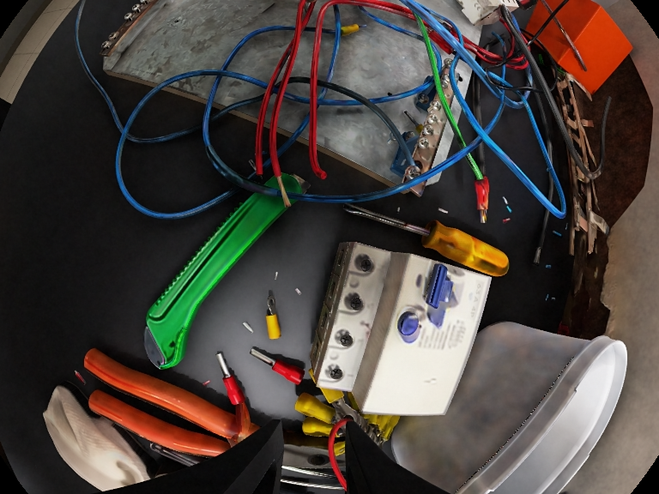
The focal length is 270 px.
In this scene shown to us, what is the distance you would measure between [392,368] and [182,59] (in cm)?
23.8

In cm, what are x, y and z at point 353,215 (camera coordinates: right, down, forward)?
(1.6, -2.0, 17.4)

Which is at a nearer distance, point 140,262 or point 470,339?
point 470,339

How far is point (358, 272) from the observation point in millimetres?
123

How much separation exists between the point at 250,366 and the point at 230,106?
17.2 centimetres

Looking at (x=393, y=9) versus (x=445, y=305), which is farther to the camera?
(x=393, y=9)

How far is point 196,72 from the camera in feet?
0.42

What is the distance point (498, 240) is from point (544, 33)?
283mm

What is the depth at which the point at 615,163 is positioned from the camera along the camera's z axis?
0.676ft

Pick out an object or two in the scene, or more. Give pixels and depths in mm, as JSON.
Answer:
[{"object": "black wire", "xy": [543, 118], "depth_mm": 193}, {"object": "blue wire", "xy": [462, 103], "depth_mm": 117}, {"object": "white circuit breaker", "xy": [379, 310], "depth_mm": 121}, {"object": "green utility knife", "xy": [178, 314], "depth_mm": 143}, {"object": "orange pliers", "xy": [152, 389], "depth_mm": 134}]

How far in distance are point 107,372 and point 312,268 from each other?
16.8cm

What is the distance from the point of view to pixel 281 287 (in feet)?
0.55

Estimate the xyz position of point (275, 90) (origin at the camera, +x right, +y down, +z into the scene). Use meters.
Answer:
(-0.033, -0.095, 0.142)

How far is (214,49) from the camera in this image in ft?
0.48

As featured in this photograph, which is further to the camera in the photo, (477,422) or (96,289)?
(96,289)

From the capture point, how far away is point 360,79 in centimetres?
16.5

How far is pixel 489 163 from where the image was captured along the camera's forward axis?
0.19 meters

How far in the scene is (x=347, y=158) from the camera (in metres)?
0.16
